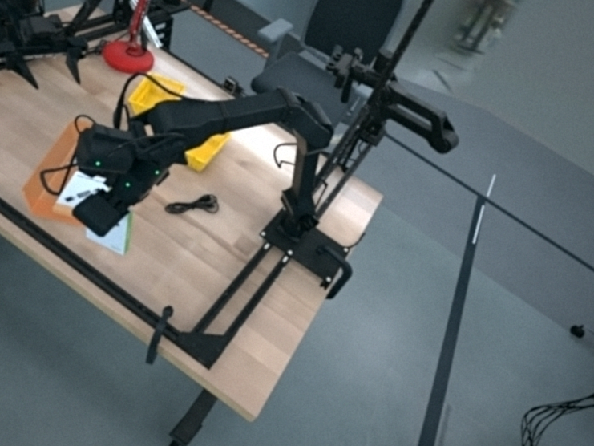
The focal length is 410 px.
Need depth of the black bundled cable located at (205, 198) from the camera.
approx. 1018 mm
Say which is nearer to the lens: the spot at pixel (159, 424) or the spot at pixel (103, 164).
the spot at pixel (103, 164)
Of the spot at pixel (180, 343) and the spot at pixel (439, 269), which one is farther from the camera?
the spot at pixel (439, 269)
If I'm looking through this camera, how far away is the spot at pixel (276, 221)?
approx. 1043 mm
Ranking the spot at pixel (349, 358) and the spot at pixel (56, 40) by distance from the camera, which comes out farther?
the spot at pixel (349, 358)
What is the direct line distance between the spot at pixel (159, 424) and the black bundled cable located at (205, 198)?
approx. 881 mm
